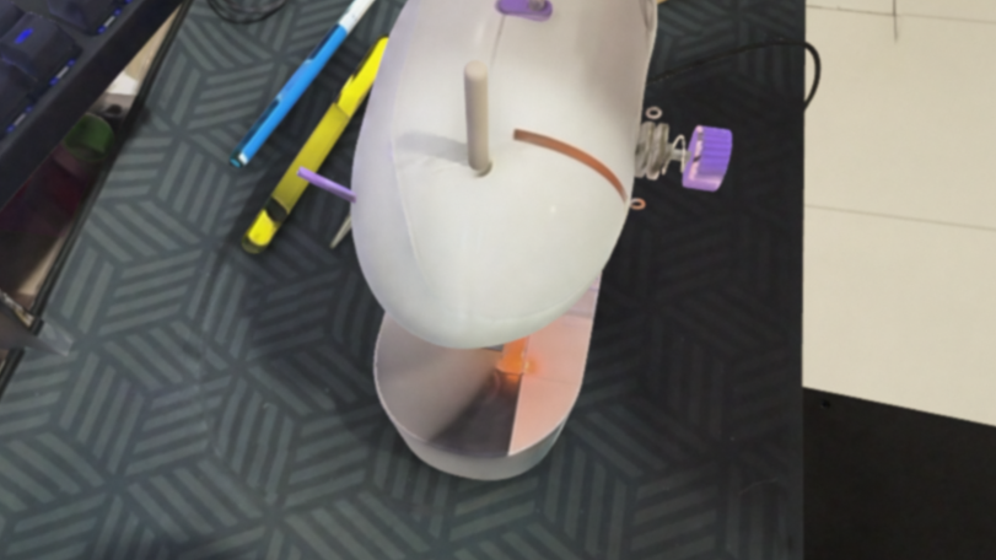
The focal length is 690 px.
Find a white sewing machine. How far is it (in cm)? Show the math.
Position in the image: (529, 25)
Endpoints: (374, 80), (618, 236)
Apparent span = √((618 - 374)² + (236 - 80)²) = 290 px
Actual span ≈ 8.7 cm
Depth = focal length · actual span / apparent span = 690 · 8.7 / 290 = 20.7 cm
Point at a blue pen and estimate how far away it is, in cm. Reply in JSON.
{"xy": [332, 37], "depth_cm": 43.7}
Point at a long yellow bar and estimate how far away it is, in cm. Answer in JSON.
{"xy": [313, 160], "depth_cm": 40.8}
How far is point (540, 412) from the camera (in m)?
0.282
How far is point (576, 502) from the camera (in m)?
0.326
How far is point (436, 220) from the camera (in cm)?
18.6
